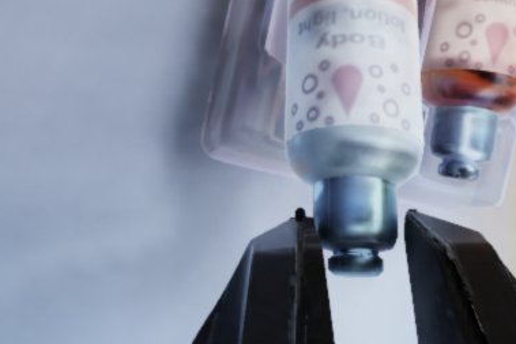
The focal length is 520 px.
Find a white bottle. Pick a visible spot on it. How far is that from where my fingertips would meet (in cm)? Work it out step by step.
Where the fingertips would meet: pixel (354, 222), depth ~ 10.7 cm
White bottle: pixel (330, 53), depth ~ 10.1 cm
Forward = object depth - fingertip depth = 10.1 - 10.7 = -0.6 cm
Right of the fingertips ~ -0.5 cm
Down from the fingertips ~ -3.3 cm
Straight-line distance = sqrt(forward**2 + right**2 + down**2) = sqrt((-0.6)**2 + (-0.5)**2 + (-3.3)**2) = 3.4 cm
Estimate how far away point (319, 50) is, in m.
0.10
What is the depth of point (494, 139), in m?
0.14
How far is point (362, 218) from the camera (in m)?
0.10
